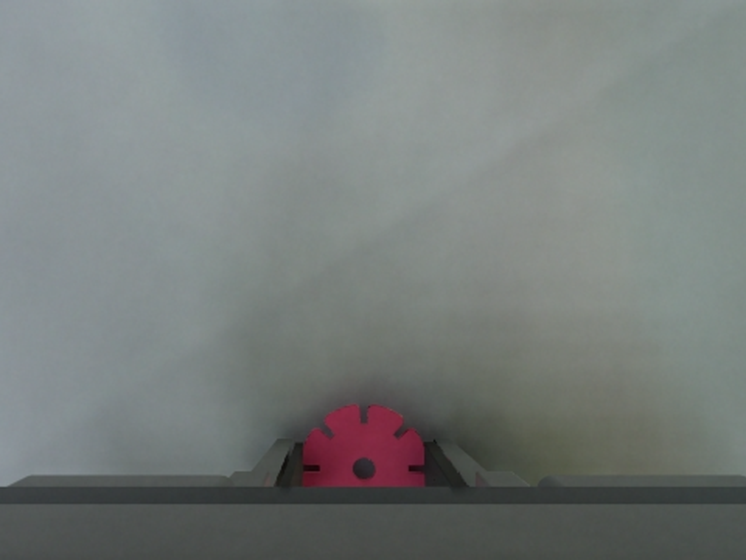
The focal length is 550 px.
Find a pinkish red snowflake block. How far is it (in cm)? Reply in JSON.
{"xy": [403, 451], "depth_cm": 14.0}
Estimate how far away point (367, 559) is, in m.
0.037
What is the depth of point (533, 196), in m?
0.149
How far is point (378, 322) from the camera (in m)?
0.147
